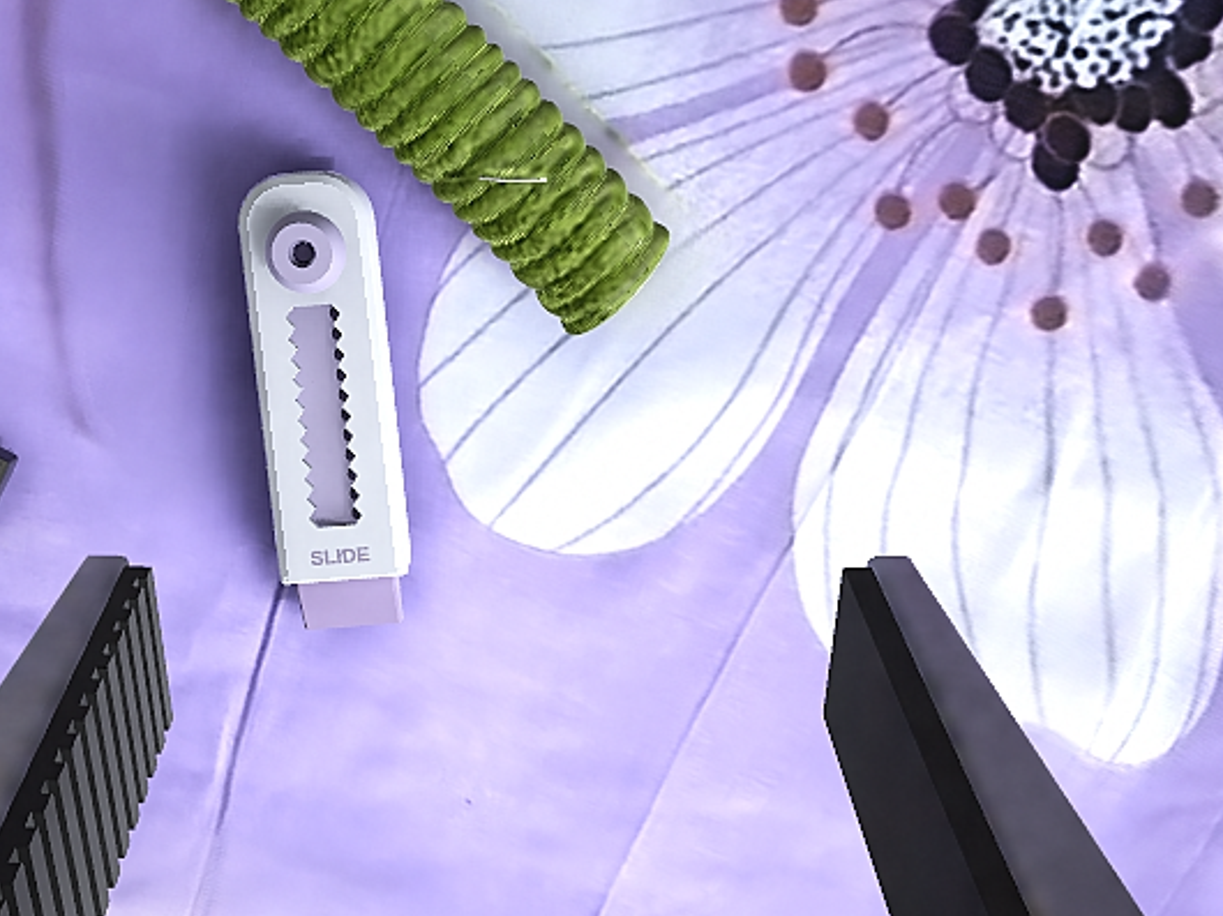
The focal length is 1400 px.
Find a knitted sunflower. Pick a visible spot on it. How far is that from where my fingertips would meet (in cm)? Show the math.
Where the fingertips would meet: pixel (499, 583), depth ~ 16.7 cm
Knitted sunflower: pixel (404, 61), depth ~ 20.7 cm
Ahead = object depth - fingertip depth = 20.7 - 16.7 = 4.0 cm
Right of the fingertips ~ -1.4 cm
Down from the fingertips ~ -7.5 cm
Total distance = sqrt(ahead**2 + right**2 + down**2) = sqrt(4.0**2 + (-1.4)**2 + (-7.5)**2) = 8.6 cm
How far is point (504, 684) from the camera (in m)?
0.258
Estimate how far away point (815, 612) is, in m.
0.255
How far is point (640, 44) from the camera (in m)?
0.230
